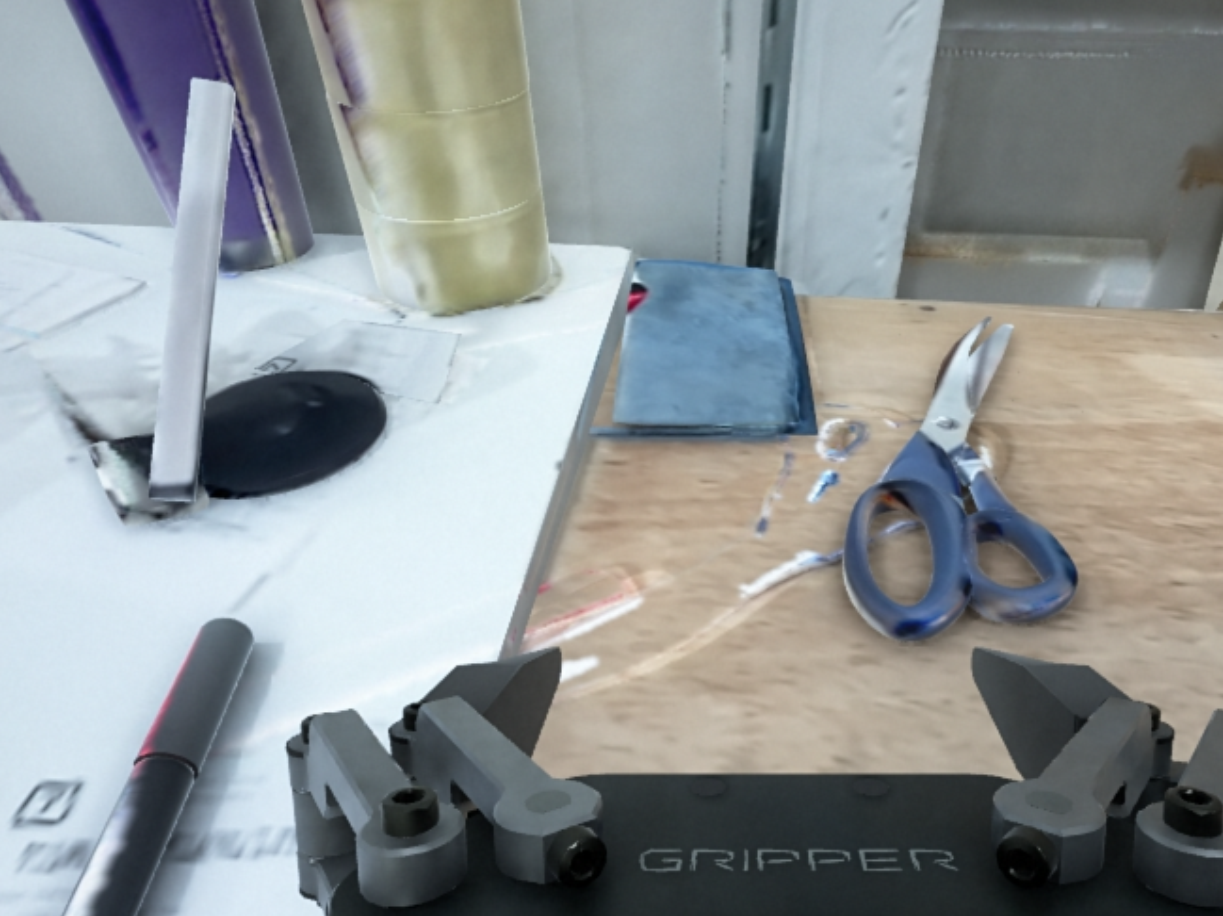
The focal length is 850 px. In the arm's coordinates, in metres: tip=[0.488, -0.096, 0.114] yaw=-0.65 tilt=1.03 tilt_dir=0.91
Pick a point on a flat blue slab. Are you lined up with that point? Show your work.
Flat blue slab: pixel (677, 376)
Spot straight below the gripper: (756, 785)
Error right in the picture: about -0.032 m
Error up in the picture: about 0.198 m
Picture right, in the arm's axes = (cos(yaw), sin(yaw)) = (cos(-0.65), sin(-0.65)) = (0.796, -0.605)
Picture up, in the arm's axes = (-sin(yaw), cos(yaw)) = (0.605, 0.796)
Move = error right * picture right + error up * picture up = -0.032 * (0.796, -0.605) + 0.198 * (0.605, 0.796) = (0.094, 0.177) m
New position = tip + move = (0.488, -0.096) + (0.094, 0.177) = (0.582, 0.081) m
Length of the move = sqrt(0.094^2 + 0.177^2) = 0.200 m
Lined up (within 0.02 m)? 0.200 >= 0.02, so no
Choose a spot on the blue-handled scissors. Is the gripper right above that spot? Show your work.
Blue-handled scissors: pixel (922, 481)
Spot straight below the gripper: (756, 785)
Error right in the picture: about 0.065 m
Error up in the picture: about 0.124 m
Picture right, in the arm's axes = (cos(yaw), sin(yaw)) = (cos(-0.65), sin(-0.65)) = (0.796, -0.605)
Picture up, in the arm's axes = (-sin(yaw), cos(yaw)) = (0.605, 0.796)
Move = error right * picture right + error up * picture up = 0.065 * (0.796, -0.605) + 0.124 * (0.605, 0.796) = (0.127, 0.059) m
New position = tip + move = (0.488, -0.096) + (0.127, 0.059) = (0.615, -0.037) m
Length of the move = sqrt(0.127^2 + 0.059^2) = 0.140 m
Lined up (within 0.02 m)? 0.140 >= 0.02, so no
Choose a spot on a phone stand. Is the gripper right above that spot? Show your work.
Phone stand: pixel (277, 428)
Spot straight below the gripper: (756, 785)
Error right in the picture: about -0.194 m
Error up in the picture: about 0.156 m
Picture right, in the arm's axes = (cos(yaw), sin(yaw)) = (cos(-0.65), sin(-0.65)) = (0.796, -0.605)
Picture up, in the arm's axes = (-sin(yaw), cos(yaw)) = (0.605, 0.796)
Move = error right * picture right + error up * picture up = -0.194 * (0.796, -0.605) + 0.156 * (0.605, 0.796) = (-0.060, 0.242) m
New position = tip + move = (0.488, -0.096) + (-0.060, 0.242) = (0.428, 0.146) m
Length of the move = sqrt((-0.060)^2 + 0.242^2) = 0.249 m
Lined up (within 0.02 m)? 0.249 >= 0.02, so no
